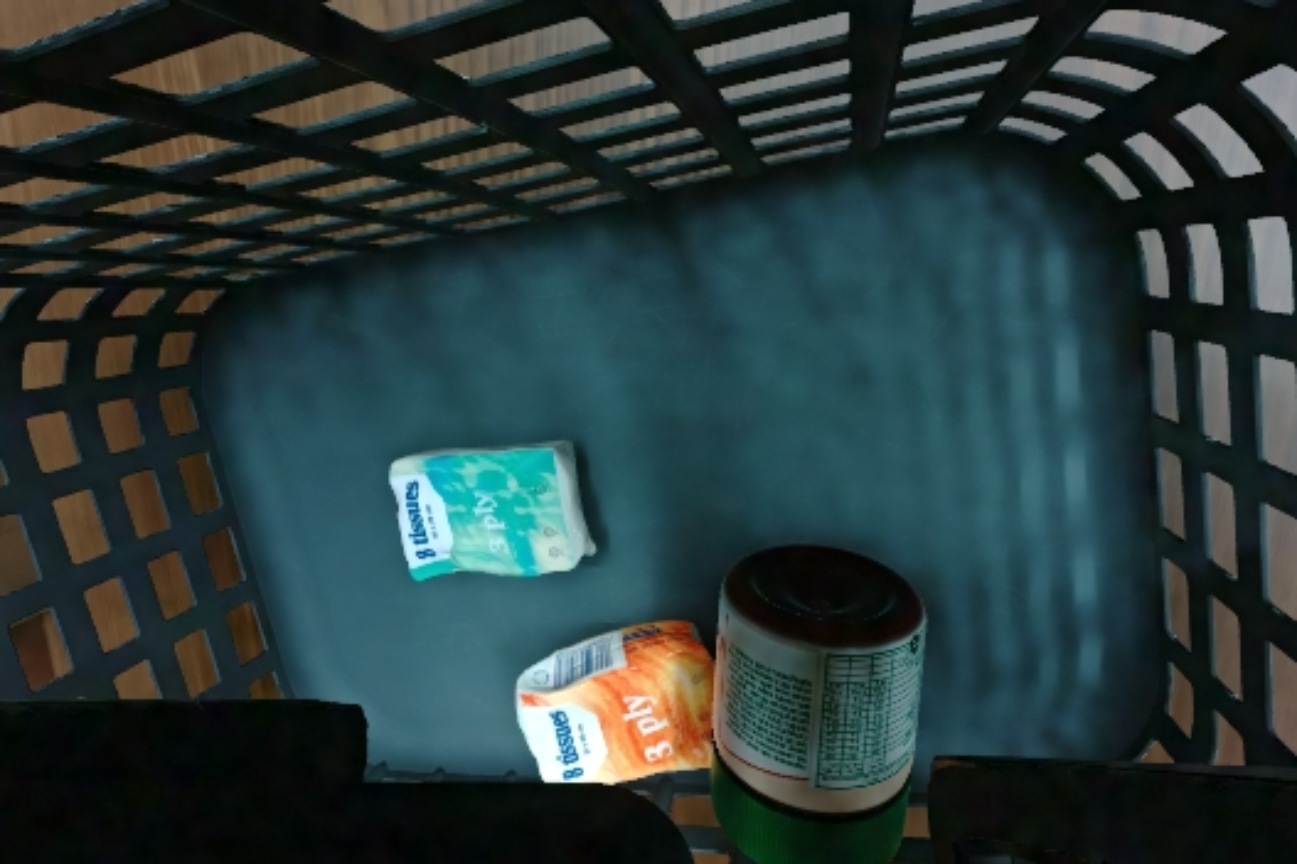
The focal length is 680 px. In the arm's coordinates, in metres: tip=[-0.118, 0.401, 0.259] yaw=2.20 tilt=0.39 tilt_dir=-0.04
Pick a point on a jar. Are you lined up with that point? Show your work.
Jar: at (793, 665)
Where the gripper would land: (760, 455)
Offset right in the image ≈ 0.019 m
Offset up in the image ≈ -0.041 m
Image right, in the arm's axes = (cos(yaw), sin(yaw)) = (cos(2.20), sin(2.20)) = (-0.589, 0.808)
Image up, in the arm's axes = (-sin(yaw), cos(yaw)) = (-0.808, -0.589)
Move = offset right × image right + offset up × image up = 0.019 × (-0.589, 0.808) + (-0.041) × (-0.808, -0.589) = (0.022, 0.040) m
Goal = tip + move = (-0.118, 0.401) + (0.022, 0.040) = (-0.096, 0.441) m
Length of the move = √(0.022² + 0.040²) = 0.046 m
Lined up (within 0.02 m)? 0.046 ≥ 0.02, so no
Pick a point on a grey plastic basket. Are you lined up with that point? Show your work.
Grey plastic basket: at (857, 289)
Where the gripper would land: (760, 455)
Offset right in the image ≈ 0.031 m
Offset up in the image ≈ 0.063 m
Image right, in the arm's axes = (cos(yaw), sin(yaw)) = (cos(2.20), sin(2.20)) = (-0.589, 0.808)
Image up, in the arm's axes = (-sin(yaw), cos(yaw)) = (-0.808, -0.589)
Move = offset right × image right + offset up × image up = 0.031 × (-0.589, 0.808) + 0.063 × (-0.808, -0.589) = (-0.069, -0.012) m
Goal = tip + move = (-0.118, 0.401) + (-0.069, -0.012) = (-0.187, 0.389) m
Length of the move = √((-0.069)² + (-0.012)²) = 0.070 m
Lined up (within 0.02 m)? 0.070 ≥ 0.02, so no
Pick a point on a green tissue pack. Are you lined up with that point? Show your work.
Green tissue pack: at (518, 530)
Where the gripper would land: (760, 455)
Offset right in the image ≈ -0.088 m
Offset up in the image ≈ -0.029 m
Image right, in the arm's axes = (cos(yaw), sin(yaw)) = (cos(2.20), sin(2.20)) = (-0.589, 0.808)
Image up, in the arm's axes = (-sin(yaw), cos(yaw)) = (-0.808, -0.589)
Move = offset right × image right + offset up × image up = -0.088 × (-0.589, 0.808) + (-0.029) × (-0.808, -0.589) = (0.075, -0.054) m
Goal = tip + move = (-0.118, 0.401) + (0.075, -0.054) = (-0.043, 0.347) m
Length of the move = √(0.075² + (-0.054)²) = 0.092 m
Lined up (within 0.02 m)? 0.092 ≥ 0.02, so no
